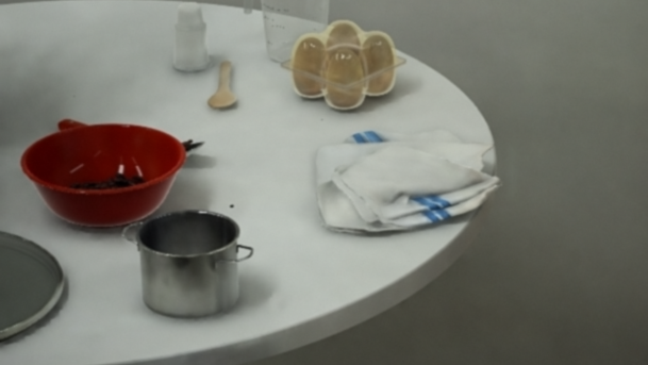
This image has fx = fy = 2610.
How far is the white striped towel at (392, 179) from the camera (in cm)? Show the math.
Real span ~ 17.3 cm
Edge pixels: (316, 185), (486, 173)
Span in the image = sqrt((486 - 316)**2 + (185 - 173)**2) = 170 px
Depth = focal length * real span / span in the image = 2610 * 17.3 / 170 = 265.6 cm
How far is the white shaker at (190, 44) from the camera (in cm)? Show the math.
Real span ~ 5.7 cm
Edge pixels: (190, 23), (192, 73)
Span in the image = sqrt((192 - 190)**2 + (73 - 23)**2) = 50 px
Depth = focal length * real span / span in the image = 2610 * 5.7 / 50 = 297.5 cm
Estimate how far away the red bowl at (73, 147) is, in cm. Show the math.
Real span ~ 14.6 cm
Edge pixels: (25, 175), (176, 175)
Span in the image = 176 - 25 = 151 px
Depth = focal length * real span / span in the image = 2610 * 14.6 / 151 = 252.4 cm
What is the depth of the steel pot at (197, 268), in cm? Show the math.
Real span ~ 10.0 cm
Edge pixels: (141, 279), (244, 245)
Span in the image = sqrt((244 - 141)**2 + (279 - 245)**2) = 108 px
Depth = focal length * real span / span in the image = 2610 * 10.0 / 108 = 241.7 cm
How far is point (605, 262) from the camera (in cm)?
328.5
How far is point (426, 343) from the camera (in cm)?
340.3
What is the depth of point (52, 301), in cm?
238.7
